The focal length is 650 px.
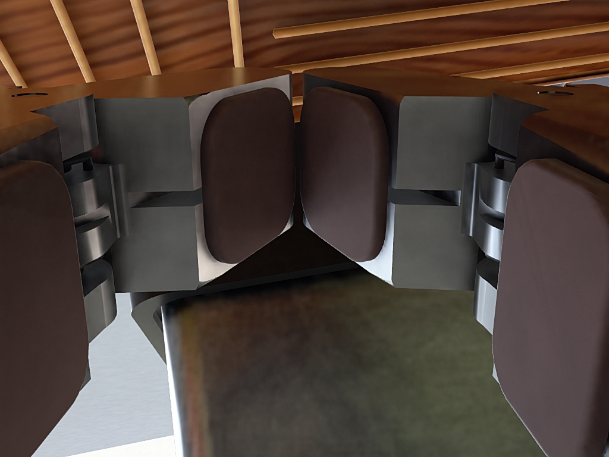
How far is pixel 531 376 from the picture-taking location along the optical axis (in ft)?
0.231

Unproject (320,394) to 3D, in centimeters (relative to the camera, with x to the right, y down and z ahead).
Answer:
(0.5, 5.2, 20.1)

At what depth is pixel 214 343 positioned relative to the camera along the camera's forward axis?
0.208 meters

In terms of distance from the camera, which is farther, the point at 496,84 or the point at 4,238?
the point at 496,84

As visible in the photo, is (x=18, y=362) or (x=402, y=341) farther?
(x=402, y=341)

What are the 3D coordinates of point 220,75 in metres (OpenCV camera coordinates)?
(-0.017, -0.030, 0.128)

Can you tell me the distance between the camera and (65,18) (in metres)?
0.139

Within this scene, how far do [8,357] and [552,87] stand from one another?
8.4 cm

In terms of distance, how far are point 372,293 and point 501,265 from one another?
0.140 metres

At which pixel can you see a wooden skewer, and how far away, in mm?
(450, 9), 160 mm

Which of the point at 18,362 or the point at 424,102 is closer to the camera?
the point at 18,362

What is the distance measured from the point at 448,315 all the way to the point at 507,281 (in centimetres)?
14.2

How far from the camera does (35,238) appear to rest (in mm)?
67

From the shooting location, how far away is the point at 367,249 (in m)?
0.113

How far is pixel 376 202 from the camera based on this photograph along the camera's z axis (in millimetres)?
108

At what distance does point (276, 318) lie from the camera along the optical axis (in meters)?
0.212

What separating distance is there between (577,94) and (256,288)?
0.462ft

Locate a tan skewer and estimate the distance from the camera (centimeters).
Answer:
(234, 13), 14.7 centimeters

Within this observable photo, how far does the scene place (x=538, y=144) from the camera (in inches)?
2.81
